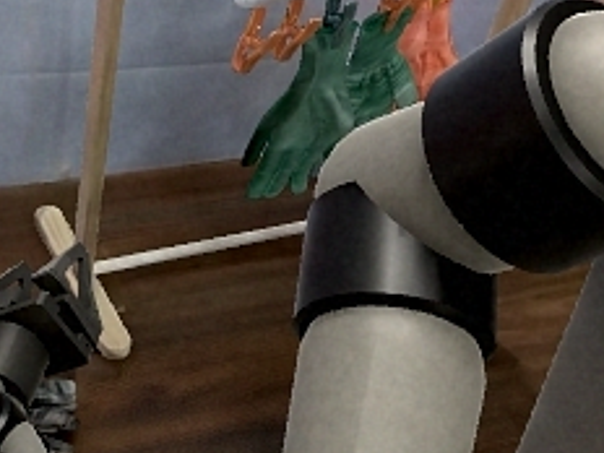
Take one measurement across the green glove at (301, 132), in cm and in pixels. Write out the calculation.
Actual size ≈ 16.8 cm
Opposite edges: (265, 197), (351, 46)
Size in pixels = √((351 - 265)² + (197 - 46)²) = 174 px
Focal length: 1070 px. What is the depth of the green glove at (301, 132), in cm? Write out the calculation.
Distance = focal length × actual size / size in pixels = 1070 × 16.8 / 174 = 103.3 cm
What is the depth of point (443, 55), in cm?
111.0
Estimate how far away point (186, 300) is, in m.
1.09
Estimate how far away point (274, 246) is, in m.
1.18
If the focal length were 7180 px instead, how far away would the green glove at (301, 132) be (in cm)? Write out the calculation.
Distance = focal length × actual size / size in pixels = 7180 × 16.8 / 174 = 693.2 cm
